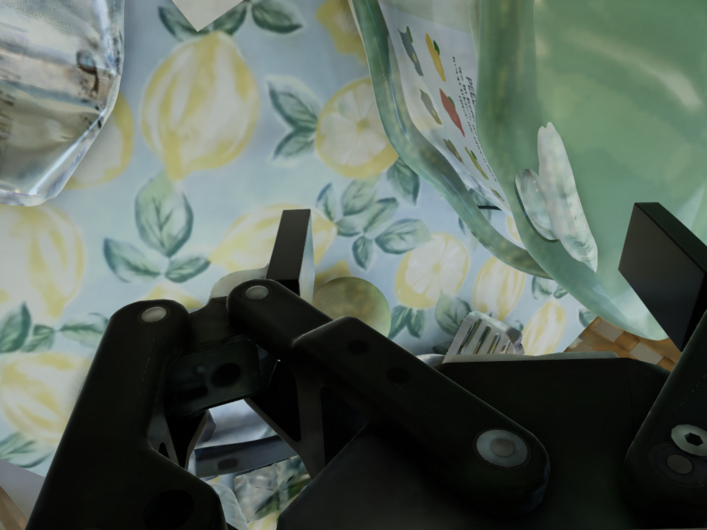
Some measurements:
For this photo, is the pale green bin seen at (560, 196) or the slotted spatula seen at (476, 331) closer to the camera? The pale green bin.
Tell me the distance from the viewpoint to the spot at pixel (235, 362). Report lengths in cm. 11.3cm.
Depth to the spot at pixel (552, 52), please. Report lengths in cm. 20.2cm.
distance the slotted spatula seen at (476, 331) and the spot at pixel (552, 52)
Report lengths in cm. 36.4cm.
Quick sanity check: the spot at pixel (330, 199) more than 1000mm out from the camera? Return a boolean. False
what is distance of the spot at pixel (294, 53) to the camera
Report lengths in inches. 15.0in.
